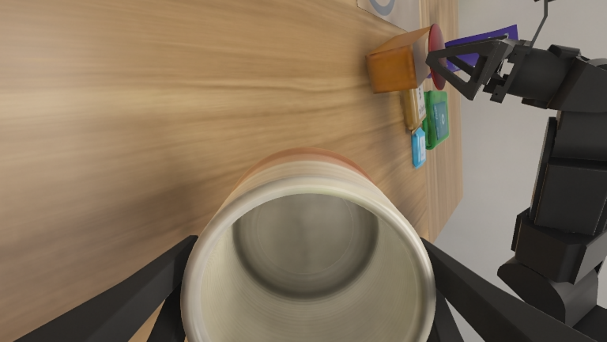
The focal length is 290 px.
[request] What is the true 3D distance from the red round coaster at 438,38 to the orange box at 408,70? Give it in mm.
[reply] about 64 millimeters
[request] What is the true 3D distance from point 64,267 to point 435,326? Give it in mm.
[reply] about 215 millimeters
[request] What is the true 3D distance from point 373,150 to point 32,42? Give it in mm.
[reply] about 457 millimeters
[request] What is the true 3D distance from point 96,153 to point 443,239? Give it in mm.
[reply] about 1380 millimeters
[request] So how far away from us is the red round coaster at 438,38 in this picture? Give it in mm.
[reply] about 411 millimeters
[request] which of point 280,279 and point 373,150 does the camera see from farther away
[reply] point 373,150
